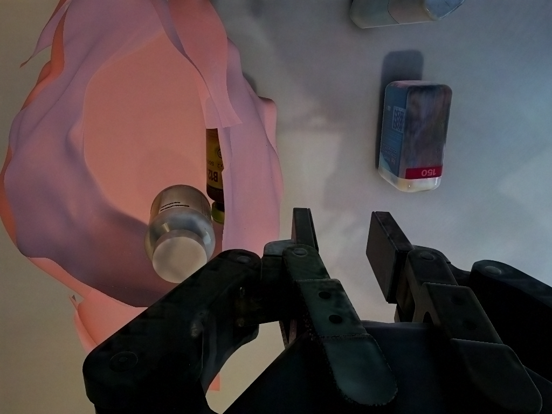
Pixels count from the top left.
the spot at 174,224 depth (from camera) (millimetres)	298
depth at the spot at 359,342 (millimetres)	78
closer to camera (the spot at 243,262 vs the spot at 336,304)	spot at 336,304
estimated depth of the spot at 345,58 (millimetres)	356
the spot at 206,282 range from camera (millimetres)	106
